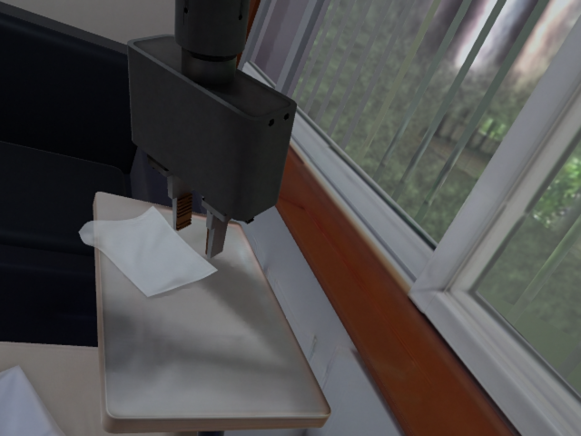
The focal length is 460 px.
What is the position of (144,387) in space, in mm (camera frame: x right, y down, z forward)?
(-101, 118, 320)

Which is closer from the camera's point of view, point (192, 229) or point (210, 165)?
point (210, 165)

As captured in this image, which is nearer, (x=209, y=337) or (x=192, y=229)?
(x=209, y=337)

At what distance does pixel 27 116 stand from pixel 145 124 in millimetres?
1458

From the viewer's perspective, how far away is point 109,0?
1768 mm

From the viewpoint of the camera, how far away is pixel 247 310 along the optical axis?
1.454ft

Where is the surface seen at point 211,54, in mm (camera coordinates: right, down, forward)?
(-50, -103, 291)

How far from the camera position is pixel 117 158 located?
68.30 inches

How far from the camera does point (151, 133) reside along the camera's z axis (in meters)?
0.359

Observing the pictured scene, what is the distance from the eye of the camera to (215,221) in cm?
37.7

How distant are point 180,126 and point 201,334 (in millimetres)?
174

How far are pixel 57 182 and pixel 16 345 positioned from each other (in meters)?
1.018

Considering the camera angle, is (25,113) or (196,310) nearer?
(196,310)

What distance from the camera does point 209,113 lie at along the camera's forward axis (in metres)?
0.302

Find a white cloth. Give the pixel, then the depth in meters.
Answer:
[163, 257], 0.451 meters

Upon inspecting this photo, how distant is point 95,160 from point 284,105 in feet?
5.212

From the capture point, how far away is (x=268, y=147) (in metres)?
0.303

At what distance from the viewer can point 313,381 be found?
0.393 m
